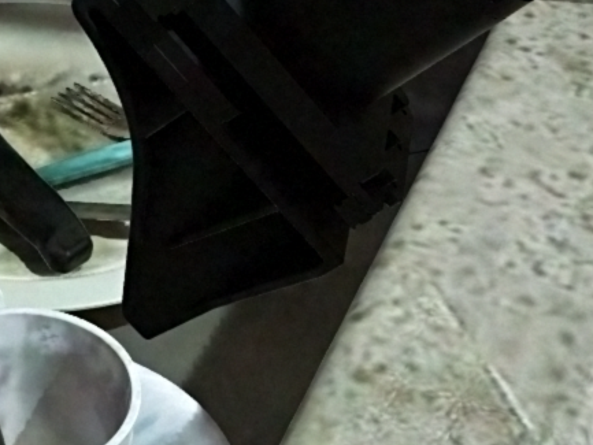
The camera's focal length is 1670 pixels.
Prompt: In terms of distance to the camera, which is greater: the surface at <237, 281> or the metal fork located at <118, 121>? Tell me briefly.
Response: The metal fork located at <118, 121>, by depth.

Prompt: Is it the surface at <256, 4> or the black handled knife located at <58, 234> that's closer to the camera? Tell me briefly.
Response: Pretty sure it's the surface at <256, 4>.

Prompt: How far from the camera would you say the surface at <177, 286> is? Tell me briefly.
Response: 48.1 centimeters from the camera.

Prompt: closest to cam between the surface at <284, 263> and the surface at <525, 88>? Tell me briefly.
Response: That's the surface at <284, 263>.

